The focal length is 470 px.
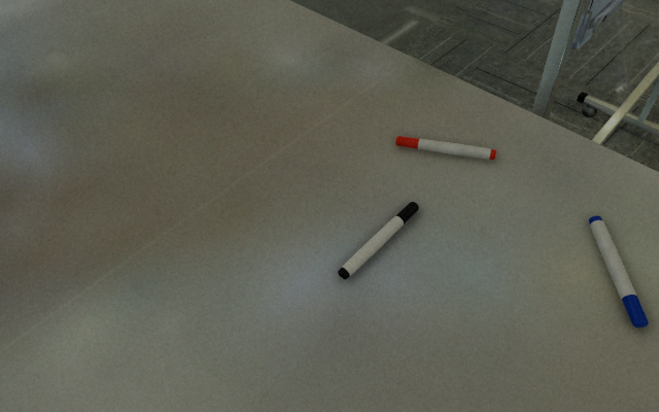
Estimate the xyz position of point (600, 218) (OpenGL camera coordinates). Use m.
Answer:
(0.233, -0.011, -0.399)

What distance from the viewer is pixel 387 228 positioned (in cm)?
41.0

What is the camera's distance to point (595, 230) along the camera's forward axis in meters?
0.394

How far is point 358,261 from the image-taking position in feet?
1.290

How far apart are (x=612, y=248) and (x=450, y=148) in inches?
6.58

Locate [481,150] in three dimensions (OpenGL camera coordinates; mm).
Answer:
(150, 54, -459)

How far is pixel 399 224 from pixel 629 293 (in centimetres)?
18.4

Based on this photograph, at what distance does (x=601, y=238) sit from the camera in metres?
0.387

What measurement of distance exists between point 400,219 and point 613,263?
0.173 metres

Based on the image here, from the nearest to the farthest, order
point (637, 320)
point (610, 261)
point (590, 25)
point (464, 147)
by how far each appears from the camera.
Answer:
point (637, 320), point (610, 261), point (464, 147), point (590, 25)

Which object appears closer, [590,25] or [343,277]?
[343,277]

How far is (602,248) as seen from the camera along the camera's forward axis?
1.257ft

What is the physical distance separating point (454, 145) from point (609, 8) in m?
0.278

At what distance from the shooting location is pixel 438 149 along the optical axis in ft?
1.542

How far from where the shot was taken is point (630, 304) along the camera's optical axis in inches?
13.75

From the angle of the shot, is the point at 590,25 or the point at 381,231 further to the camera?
the point at 590,25

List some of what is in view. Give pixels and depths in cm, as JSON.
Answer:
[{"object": "blue cap", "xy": [632, 312], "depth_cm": 34.6}, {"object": "white marker", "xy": [618, 275], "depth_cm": 36.5}]

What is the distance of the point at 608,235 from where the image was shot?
0.387m
